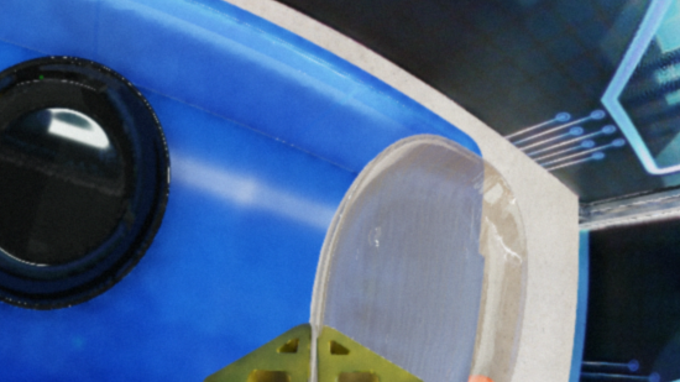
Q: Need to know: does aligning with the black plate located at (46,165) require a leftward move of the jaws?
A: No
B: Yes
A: B
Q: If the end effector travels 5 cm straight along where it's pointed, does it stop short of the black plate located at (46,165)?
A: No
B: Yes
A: B
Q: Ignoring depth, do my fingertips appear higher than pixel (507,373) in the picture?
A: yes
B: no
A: A
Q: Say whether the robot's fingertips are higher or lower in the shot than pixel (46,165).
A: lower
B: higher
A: A
